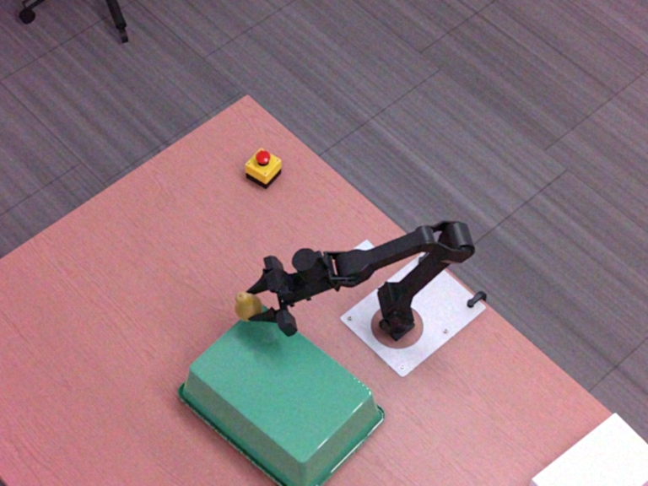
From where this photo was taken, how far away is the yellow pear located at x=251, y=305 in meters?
2.85 metres

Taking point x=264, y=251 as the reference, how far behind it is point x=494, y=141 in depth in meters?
1.16 metres

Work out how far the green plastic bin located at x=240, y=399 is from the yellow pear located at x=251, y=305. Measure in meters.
0.21 metres

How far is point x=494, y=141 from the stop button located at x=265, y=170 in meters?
1.32 metres

